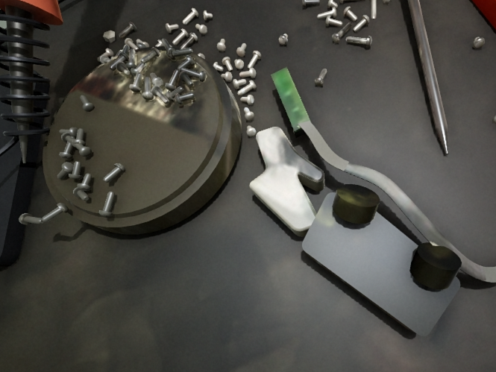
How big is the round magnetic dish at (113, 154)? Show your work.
True span ≈ 9.9 cm
Edge pixels: (113, 232), (173, 46)
Span in pixels = sqrt((173 - 113)^2 + (232 - 46)^2) = 195 px
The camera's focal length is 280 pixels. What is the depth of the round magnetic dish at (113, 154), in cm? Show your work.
Depth = focal length * true span / span in pixels = 280 * 9.9 / 195 = 14.2 cm
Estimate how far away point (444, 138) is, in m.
0.130
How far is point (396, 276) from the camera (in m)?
0.106
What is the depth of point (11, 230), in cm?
14.7
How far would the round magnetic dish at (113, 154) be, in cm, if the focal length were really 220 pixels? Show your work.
Depth = focal length * true span / span in pixels = 220 * 9.9 / 195 = 11.2 cm
